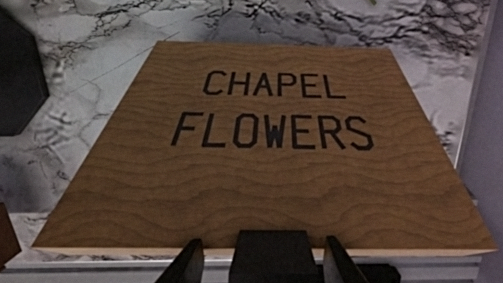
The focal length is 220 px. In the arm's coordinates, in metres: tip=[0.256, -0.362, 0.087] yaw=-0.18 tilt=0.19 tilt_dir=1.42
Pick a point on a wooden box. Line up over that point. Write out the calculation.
Wooden box: pixel (199, 120)
Going straight down, the gripper lands at: (264, 238)
Error right in the picture ≈ -0.042 m
Error up in the picture ≈ 0.039 m
Picture right, in the arm's axes = (cos(yaw), sin(yaw)) = (cos(-0.18), sin(-0.18)) = (0.984, -0.179)
Picture up, in the arm's axes = (-sin(yaw), cos(yaw)) = (0.179, 0.984)
Move = error right × picture right + error up × picture up = -0.042 × (0.984, -0.179) + 0.039 × (0.179, 0.984) = (-0.034, 0.046) m
Goal = tip + move = (0.256, -0.362) + (-0.034, 0.046) = (0.222, -0.316) m
Length of the move = √((-0.034)² + 0.046²) = 0.057 m
Lined up to begin with (within 0.02 m)? 0.057 ≥ 0.02, so no
